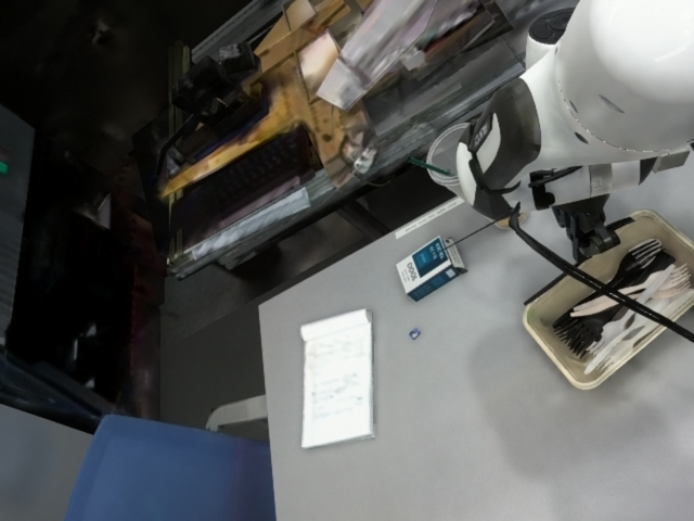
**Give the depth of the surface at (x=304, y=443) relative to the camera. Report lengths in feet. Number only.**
4.1

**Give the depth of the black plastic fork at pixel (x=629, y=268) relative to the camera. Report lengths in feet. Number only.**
3.4

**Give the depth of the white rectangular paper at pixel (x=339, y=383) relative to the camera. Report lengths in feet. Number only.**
4.1

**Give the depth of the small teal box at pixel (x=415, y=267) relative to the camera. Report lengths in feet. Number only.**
4.1

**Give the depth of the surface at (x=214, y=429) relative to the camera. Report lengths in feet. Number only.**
4.7

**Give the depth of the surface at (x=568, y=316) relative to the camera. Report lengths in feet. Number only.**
3.5

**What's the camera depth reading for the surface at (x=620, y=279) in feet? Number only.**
3.5

